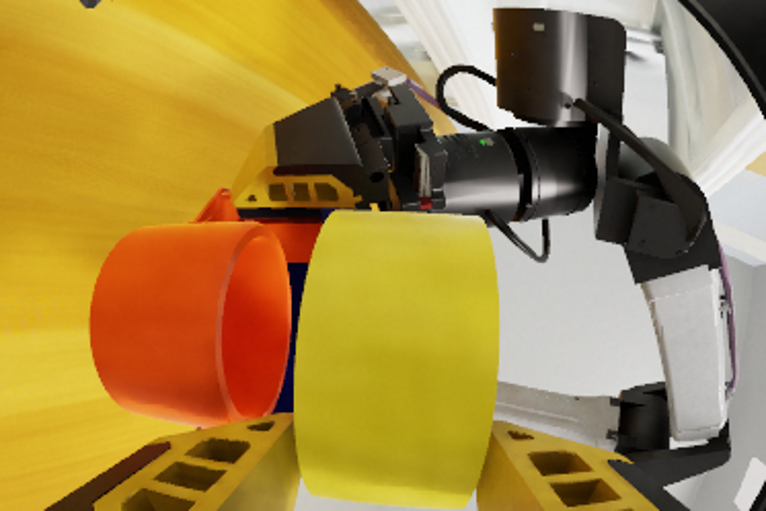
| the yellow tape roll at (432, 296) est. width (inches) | 1.8 |
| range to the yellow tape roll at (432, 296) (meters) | 0.085 |
